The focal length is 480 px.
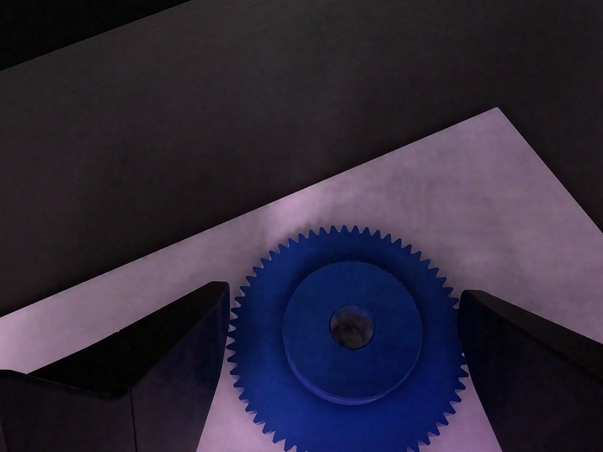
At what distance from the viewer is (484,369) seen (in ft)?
0.316

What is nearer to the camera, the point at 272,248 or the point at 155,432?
the point at 155,432

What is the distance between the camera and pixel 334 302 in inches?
4.53

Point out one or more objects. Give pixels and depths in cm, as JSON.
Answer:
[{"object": "blue round disc", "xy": [272, 343], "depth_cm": 12.1}]

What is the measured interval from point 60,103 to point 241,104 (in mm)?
66

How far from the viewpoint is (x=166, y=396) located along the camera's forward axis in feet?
0.237

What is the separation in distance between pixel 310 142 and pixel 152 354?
4.40 inches

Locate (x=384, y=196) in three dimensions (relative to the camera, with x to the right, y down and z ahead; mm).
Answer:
(26, -9, 151)

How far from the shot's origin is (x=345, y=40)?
7.39 inches

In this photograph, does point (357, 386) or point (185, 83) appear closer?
point (357, 386)

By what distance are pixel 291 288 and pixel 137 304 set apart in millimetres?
45

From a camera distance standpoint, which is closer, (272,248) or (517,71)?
(272,248)

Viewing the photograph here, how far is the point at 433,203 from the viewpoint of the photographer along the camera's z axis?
0.150 metres

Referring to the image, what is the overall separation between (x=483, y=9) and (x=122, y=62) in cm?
14.6

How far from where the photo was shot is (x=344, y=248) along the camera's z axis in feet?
0.434

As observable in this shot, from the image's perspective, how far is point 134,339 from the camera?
0.243ft

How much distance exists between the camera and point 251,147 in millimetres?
166

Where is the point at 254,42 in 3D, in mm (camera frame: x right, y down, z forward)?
(-18, -72, 187)
